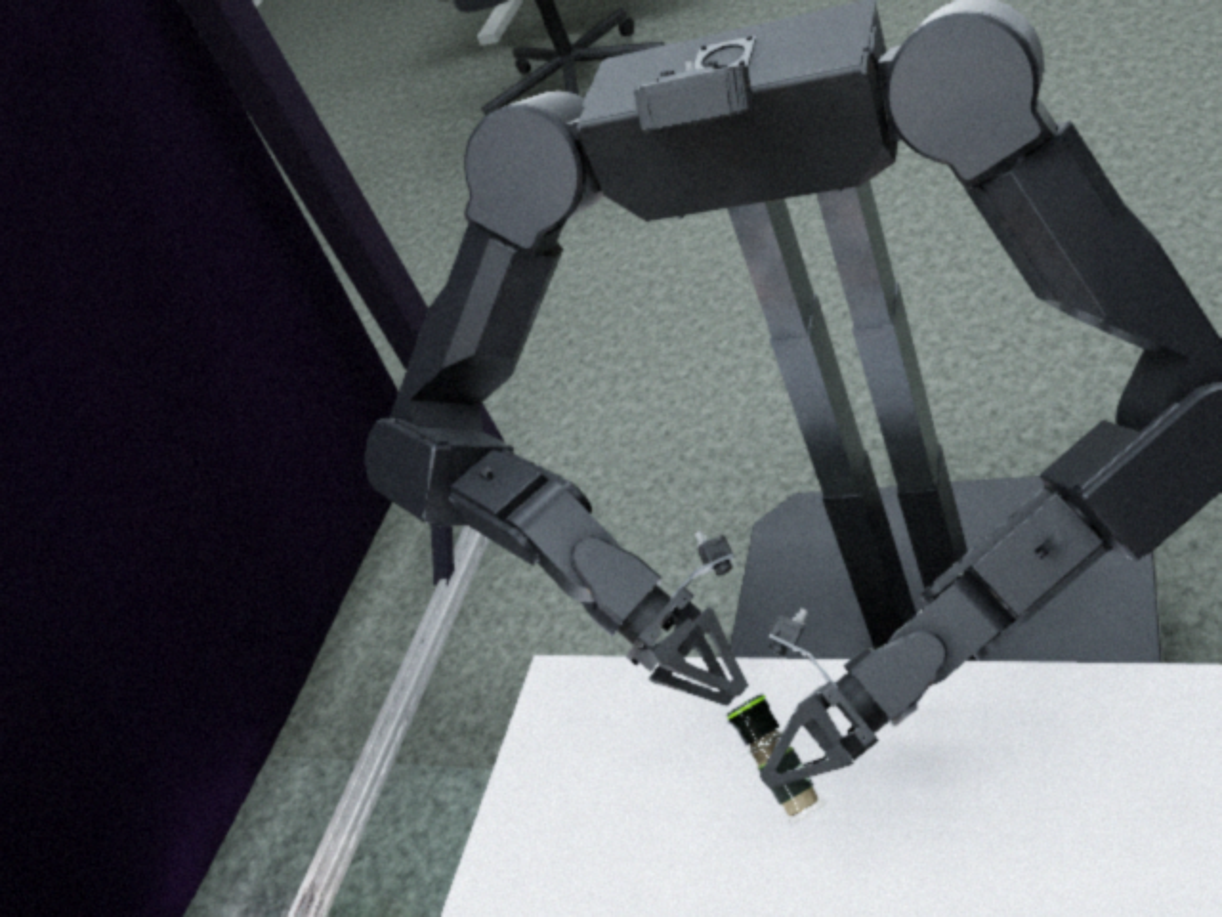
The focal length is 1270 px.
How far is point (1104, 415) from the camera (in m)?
2.317
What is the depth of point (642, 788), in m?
1.384
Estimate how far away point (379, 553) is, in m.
2.756
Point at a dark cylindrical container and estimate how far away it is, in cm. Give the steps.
Location: (751, 713)
Endpoints: (741, 703), (772, 752)
Apparent size = sqrt((772 - 741)^2 + (752 - 703)^2) = 58 px
Real size: about 5.0 cm
Depth = focal length * real size / apparent size = 1270 * 5.0 / 58 = 109.5 cm
